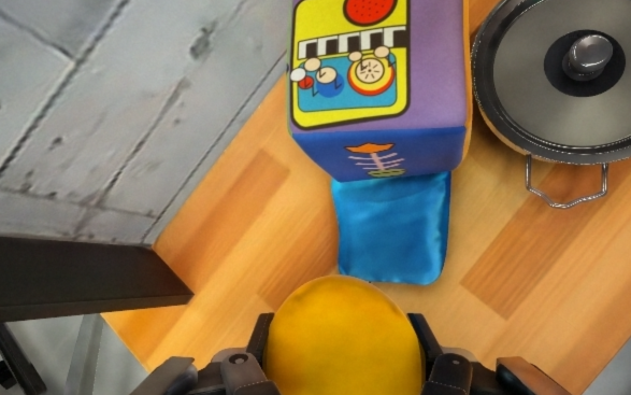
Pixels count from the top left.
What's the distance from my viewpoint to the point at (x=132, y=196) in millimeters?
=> 245 millimetres.
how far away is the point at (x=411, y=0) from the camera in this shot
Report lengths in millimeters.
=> 173 millimetres.
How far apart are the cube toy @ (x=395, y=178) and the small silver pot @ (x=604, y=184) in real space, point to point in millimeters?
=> 102 millimetres.
